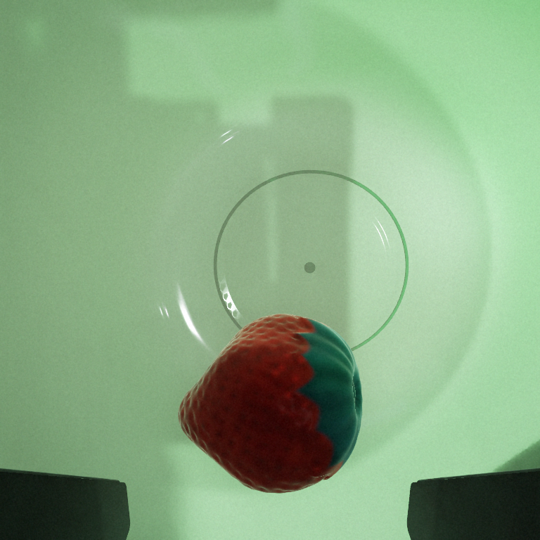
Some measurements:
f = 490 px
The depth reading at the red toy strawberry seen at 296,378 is 112 mm.
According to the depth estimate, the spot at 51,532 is 68 mm from the camera.
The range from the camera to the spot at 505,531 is 63 mm.
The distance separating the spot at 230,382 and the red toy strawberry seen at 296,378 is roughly 16 mm.
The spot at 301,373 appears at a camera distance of 113 mm.
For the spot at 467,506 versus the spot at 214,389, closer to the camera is the spot at 467,506.
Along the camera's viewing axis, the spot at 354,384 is 130 mm out.
